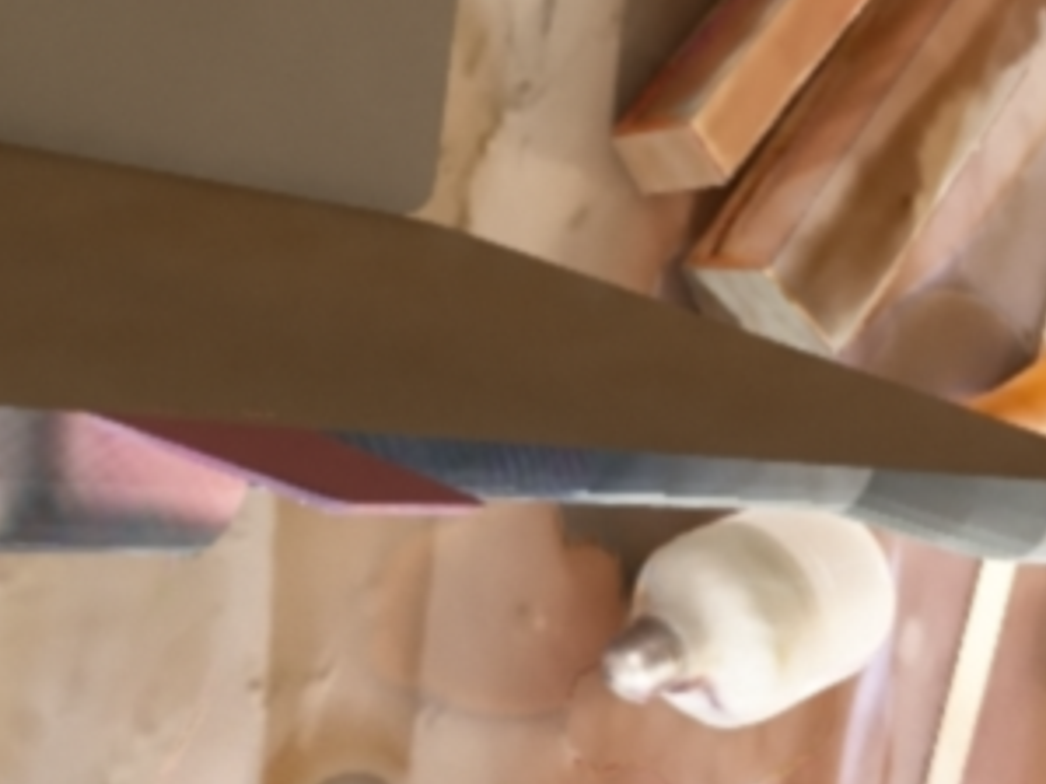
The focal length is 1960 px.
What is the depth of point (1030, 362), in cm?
96.2
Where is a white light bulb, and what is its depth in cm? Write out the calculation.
Location: (816, 586)
Edge pixels: (700, 529), (789, 706)
Size in the image = √((789 − 700)² + (706 − 529)²) = 198 px
Physical size ≈ 7.2 cm
Depth = focal length × physical size / size in the image = 1960 × 7.2 / 198 = 71.3 cm
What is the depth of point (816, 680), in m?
0.724
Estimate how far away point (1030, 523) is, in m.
0.377
